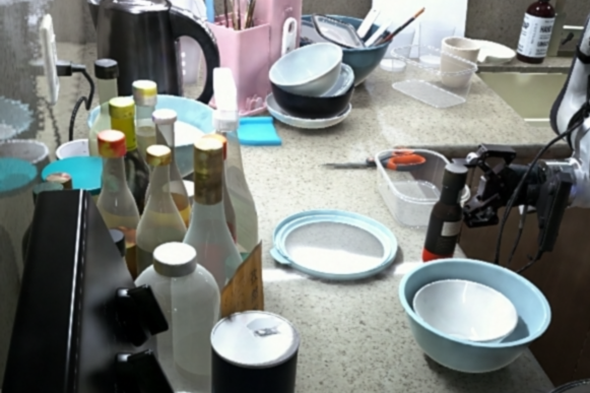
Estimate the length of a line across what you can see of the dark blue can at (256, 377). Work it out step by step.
True span ≈ 8.2 cm
Endpoints: (211, 378), (295, 377)
Span in the image = sqrt((295 - 211)^2 + (378 - 377)^2) = 84 px
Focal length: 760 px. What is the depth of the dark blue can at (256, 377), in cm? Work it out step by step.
Distance from the camera = focal length * true span / span in the image = 760 * 8.2 / 84 = 74.2 cm
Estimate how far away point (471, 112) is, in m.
1.68
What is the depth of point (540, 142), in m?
1.56
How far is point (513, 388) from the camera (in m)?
0.92
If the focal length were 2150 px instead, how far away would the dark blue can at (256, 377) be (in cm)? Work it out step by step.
Distance from the camera = focal length * true span / span in the image = 2150 * 8.2 / 84 = 209.9 cm
